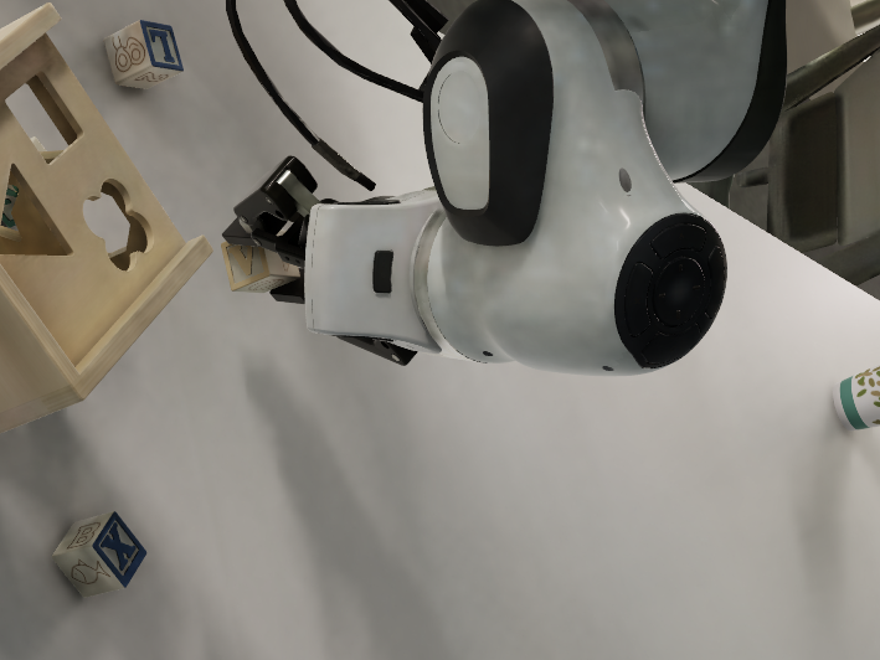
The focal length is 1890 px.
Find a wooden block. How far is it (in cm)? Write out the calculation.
Pixel: (138, 49)
Edges: (110, 64), (177, 45)
Apparent size = sqrt((177 - 110)^2 + (64 - 45)^2) = 70 px
Physical size: about 4.2 cm
Distance = focal length * physical size / apparent size = 1890 * 4.2 / 70 = 113.4 cm
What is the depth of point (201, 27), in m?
1.223
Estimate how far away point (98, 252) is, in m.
0.871
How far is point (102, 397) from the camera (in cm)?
104.2
